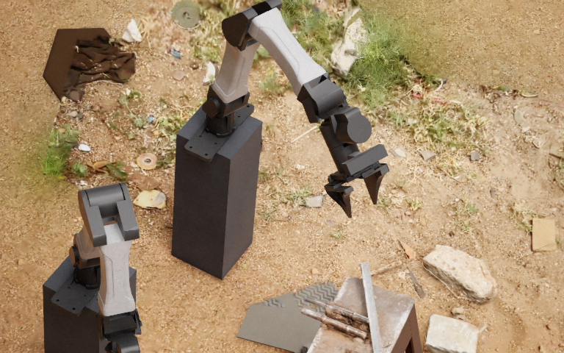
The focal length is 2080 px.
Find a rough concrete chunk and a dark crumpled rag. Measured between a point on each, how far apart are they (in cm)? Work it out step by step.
Rough concrete chunk: pixel (474, 284), depth ~ 488.0 cm
Dark crumpled rag: pixel (92, 47), depth ~ 531.4 cm
Difference across the image ~ 110.3 cm
Depth difference = 531.4 - 488.0 = 43.4 cm
Distance = sqrt(difference across the image**2 + depth difference**2) = sqrt(110.3**2 + 43.4**2) = 118.5 cm
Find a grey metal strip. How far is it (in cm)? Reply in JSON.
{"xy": [365, 268], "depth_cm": 432.7}
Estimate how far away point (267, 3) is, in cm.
425.9
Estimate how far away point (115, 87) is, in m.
5.244
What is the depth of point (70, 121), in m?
5.174
